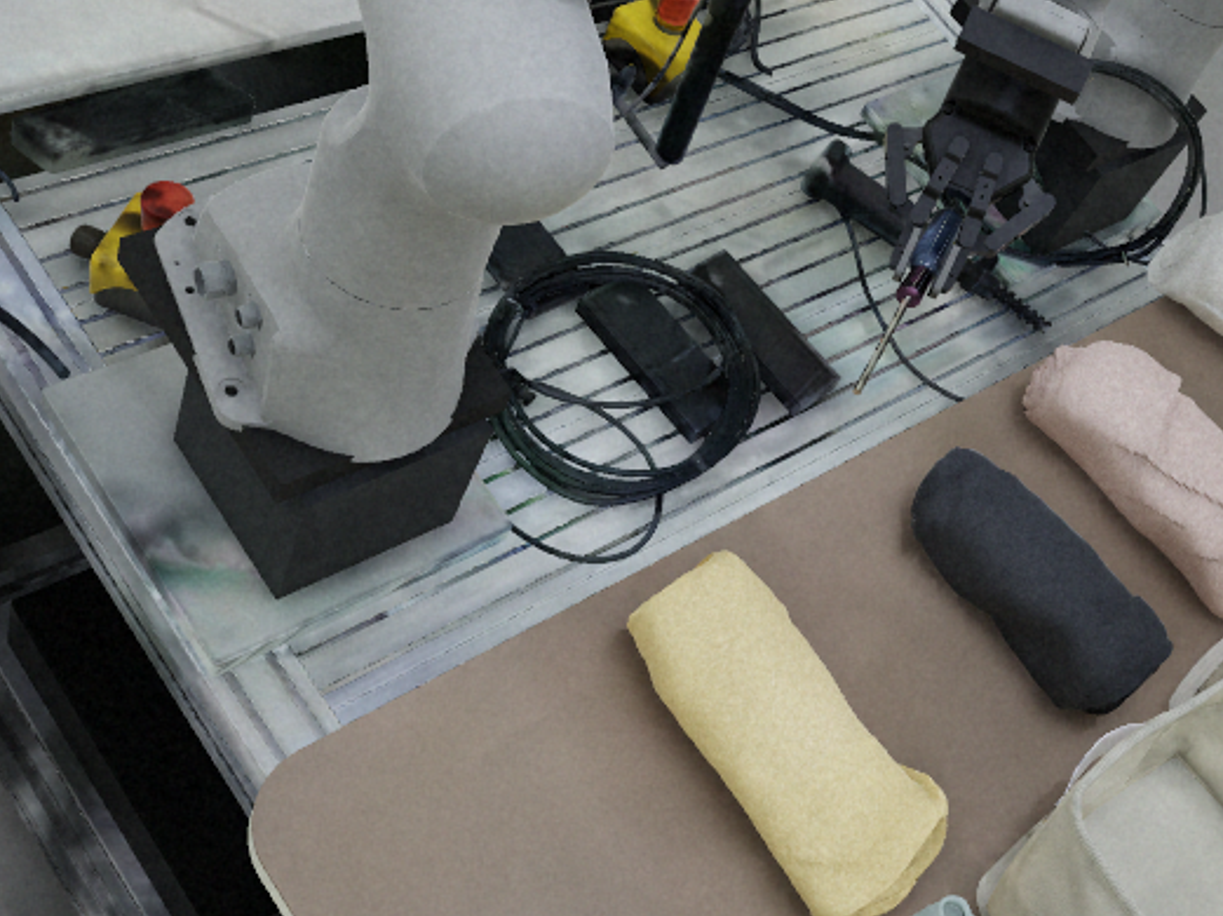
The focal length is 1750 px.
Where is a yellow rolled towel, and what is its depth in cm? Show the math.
Pixel: (825, 785)
Edges: (684, 575), (905, 896)
Size in the image = sqrt((905 - 684)^2 + (896 - 575)^2) = 390 px
True size: about 24.0 cm
Depth = focal length * true size / size in the image = 1750 * 24.0 / 390 = 107.7 cm
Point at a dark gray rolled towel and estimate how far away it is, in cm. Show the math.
Pixel: (1073, 625)
Edges: (927, 474), (1135, 691)
Size in the image = sqrt((1135 - 927)^2 + (691 - 474)^2) = 301 px
True size: about 20.6 cm
Depth = focal length * true size / size in the image = 1750 * 20.6 / 301 = 119.8 cm
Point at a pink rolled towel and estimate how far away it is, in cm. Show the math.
Pixel: (1212, 489)
Edges: (1120, 511), (1213, 422)
Size in the image = sqrt((1213 - 1120)^2 + (511 - 422)^2) = 129 px
True size: about 9.7 cm
Depth = focal length * true size / size in the image = 1750 * 9.7 / 129 = 131.6 cm
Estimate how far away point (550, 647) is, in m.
1.097
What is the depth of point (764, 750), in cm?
104.6
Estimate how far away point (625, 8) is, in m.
1.593
